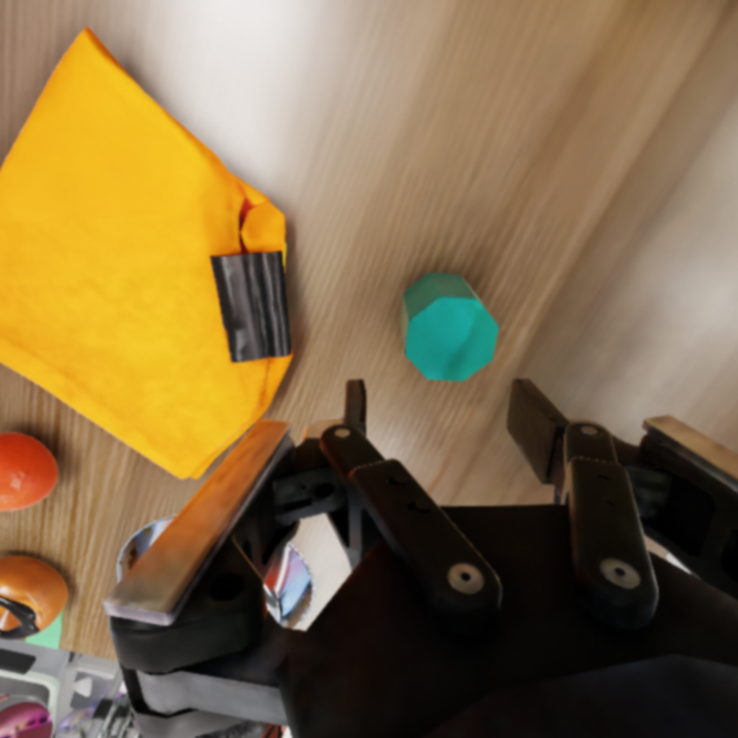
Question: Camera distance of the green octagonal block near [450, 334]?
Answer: Approx. 18.0 centimetres

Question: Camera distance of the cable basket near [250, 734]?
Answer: Approx. 122.4 centimetres

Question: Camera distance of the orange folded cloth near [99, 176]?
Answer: Approx. 17.3 centimetres

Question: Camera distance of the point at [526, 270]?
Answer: Approx. 20.9 centimetres

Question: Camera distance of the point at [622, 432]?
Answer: Approx. 25.0 centimetres

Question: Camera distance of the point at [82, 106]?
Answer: Approx. 16.1 centimetres

